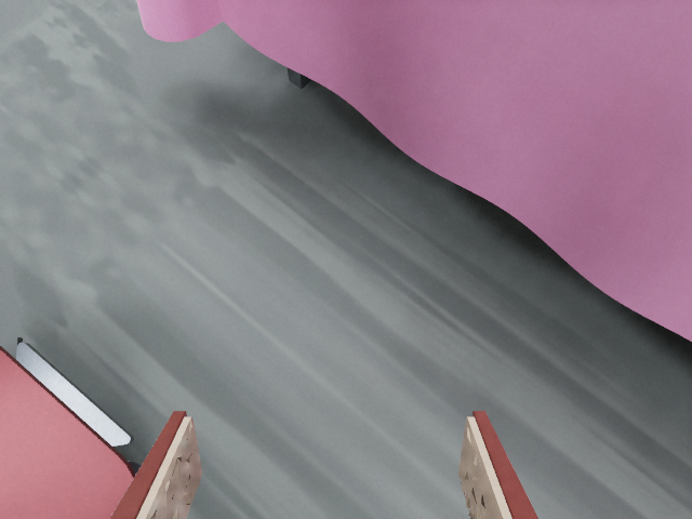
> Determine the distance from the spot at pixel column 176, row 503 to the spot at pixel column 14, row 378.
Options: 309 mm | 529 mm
529 mm
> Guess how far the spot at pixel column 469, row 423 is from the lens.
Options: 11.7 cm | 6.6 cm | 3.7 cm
11.7 cm
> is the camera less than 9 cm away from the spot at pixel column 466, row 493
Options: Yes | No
No
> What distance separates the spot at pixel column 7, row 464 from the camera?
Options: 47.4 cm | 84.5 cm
47.4 cm
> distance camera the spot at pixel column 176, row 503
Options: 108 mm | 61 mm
108 mm
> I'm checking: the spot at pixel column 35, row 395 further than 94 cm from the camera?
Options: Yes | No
No
